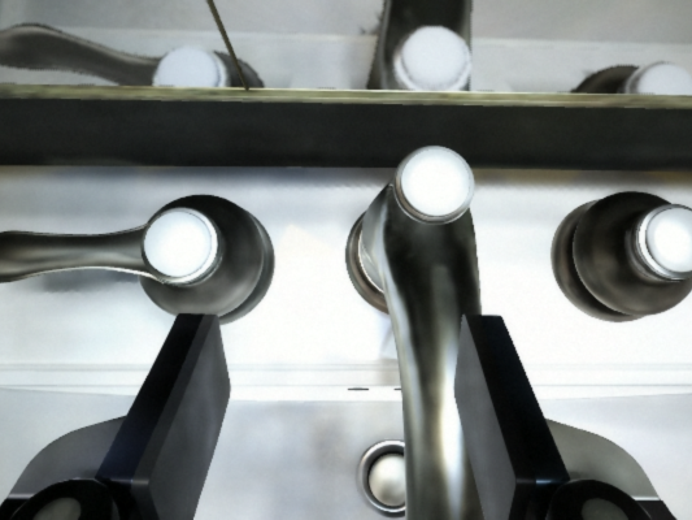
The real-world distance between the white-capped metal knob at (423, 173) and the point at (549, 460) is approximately 11.1 centimeters.
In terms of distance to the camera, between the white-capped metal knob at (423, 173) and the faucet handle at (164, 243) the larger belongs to the faucet handle.
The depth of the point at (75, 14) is 11.8 centimeters.
